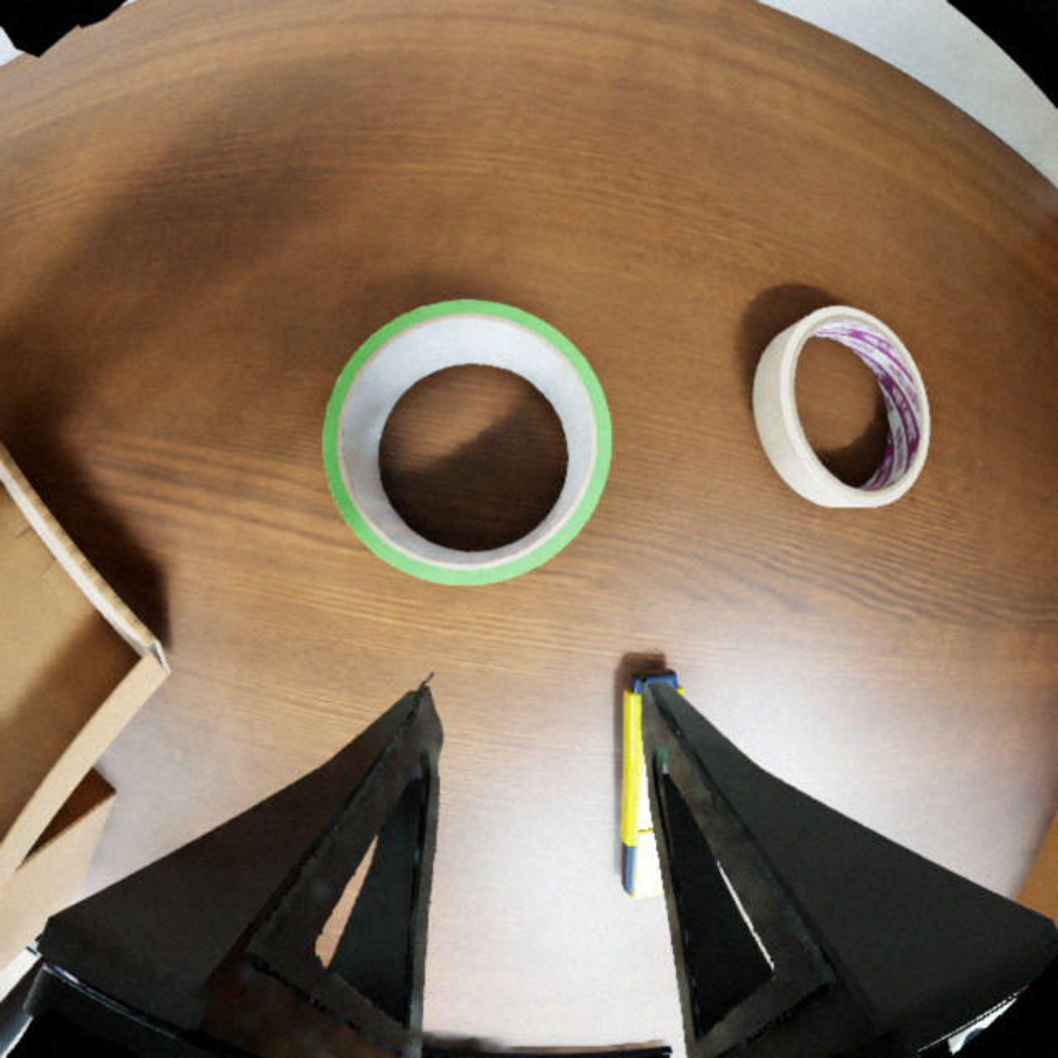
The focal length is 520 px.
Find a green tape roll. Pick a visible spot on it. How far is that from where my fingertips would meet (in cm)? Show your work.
Where the fingertips would meet: pixel (540, 716), depth ≈ 9.6 cm
Green tape roll: pixel (463, 326), depth ≈ 15.9 cm
Ahead = object depth − fingertip depth = 15.9 − 9.6 = 6.3 cm
Right of the fingertips ≈ -2.3 cm
Down from the fingertips ≈ -10.2 cm
Distance = √(ahead² + right² + down²) = √(6.3² + (-2.3)² + (-10.2)²) = 12.2 cm
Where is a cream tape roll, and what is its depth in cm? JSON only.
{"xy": [885, 347], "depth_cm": 19.3}
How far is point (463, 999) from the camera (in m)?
0.209
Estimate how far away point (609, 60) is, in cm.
20.2
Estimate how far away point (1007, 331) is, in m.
0.221
